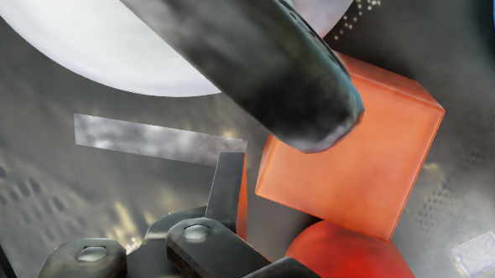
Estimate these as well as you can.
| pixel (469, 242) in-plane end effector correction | Right by 45 millimeters; down by 61 millimeters. |
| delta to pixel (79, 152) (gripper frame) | Left by 113 millimeters; down by 27 millimeters; forward by 67 millimeters. |
